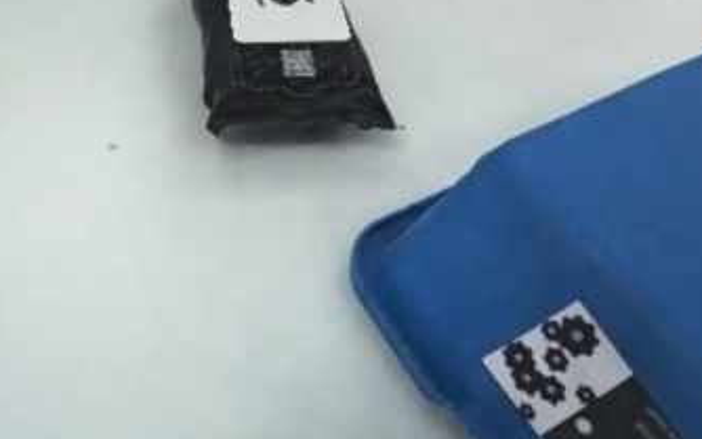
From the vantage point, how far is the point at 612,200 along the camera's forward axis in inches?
8.59

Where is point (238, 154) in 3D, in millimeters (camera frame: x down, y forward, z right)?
(-28, 304, -53)

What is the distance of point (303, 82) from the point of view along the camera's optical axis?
301 mm

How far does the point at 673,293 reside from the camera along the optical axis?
199 mm

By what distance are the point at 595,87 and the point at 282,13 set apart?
0.611 feet

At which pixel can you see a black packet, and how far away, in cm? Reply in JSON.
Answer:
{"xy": [276, 70], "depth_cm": 30.0}

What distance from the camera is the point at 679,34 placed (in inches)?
17.90

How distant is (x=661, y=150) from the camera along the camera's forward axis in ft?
0.787

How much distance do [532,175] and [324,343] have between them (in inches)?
3.76

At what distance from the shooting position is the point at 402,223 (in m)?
0.295

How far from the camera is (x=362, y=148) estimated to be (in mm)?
326

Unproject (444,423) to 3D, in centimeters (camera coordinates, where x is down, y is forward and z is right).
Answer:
(7.7, 24.3, 3.4)

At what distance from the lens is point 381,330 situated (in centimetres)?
25.7
